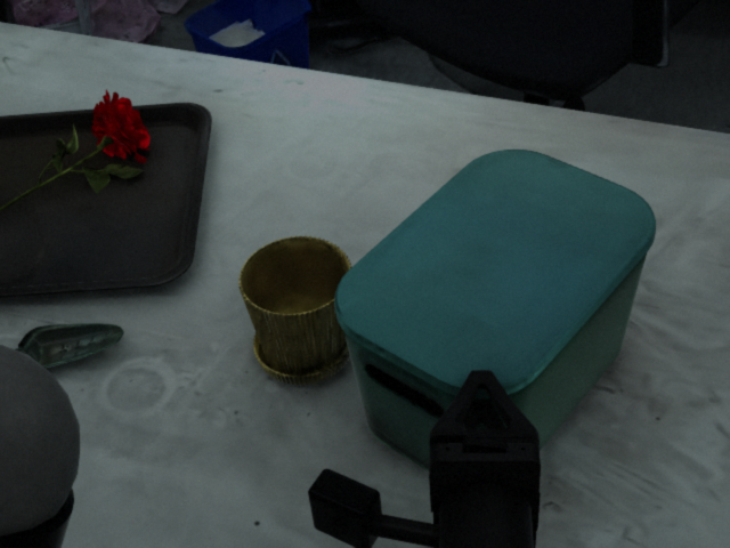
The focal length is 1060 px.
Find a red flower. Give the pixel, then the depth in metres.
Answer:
[115, 126], 1.162 metres

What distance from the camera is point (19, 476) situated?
377mm

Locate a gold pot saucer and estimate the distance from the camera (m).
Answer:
(308, 379), 0.936 m

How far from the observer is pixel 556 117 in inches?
47.25

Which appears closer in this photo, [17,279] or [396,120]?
[17,279]

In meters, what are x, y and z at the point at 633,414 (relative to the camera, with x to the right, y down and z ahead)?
(0.226, 0.119, 0.896)

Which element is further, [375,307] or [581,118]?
[581,118]

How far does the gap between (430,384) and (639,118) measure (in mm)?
1733

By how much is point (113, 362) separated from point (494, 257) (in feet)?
1.25

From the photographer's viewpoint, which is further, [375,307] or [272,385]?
[272,385]

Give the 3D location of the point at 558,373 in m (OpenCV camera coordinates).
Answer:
(0.146, 0.075, 0.804)

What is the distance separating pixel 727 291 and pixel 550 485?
27.8cm

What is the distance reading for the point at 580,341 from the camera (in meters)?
0.81

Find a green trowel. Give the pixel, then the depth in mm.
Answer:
(88,336), 992 mm

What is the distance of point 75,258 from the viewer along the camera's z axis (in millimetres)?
1084

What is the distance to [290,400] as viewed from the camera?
3.069ft

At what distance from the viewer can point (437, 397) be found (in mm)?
767

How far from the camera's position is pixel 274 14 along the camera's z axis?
95.57 inches

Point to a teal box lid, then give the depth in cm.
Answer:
(549, 222), 85.2 cm

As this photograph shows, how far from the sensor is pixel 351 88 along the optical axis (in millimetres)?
1270

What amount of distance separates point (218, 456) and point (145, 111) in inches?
19.57
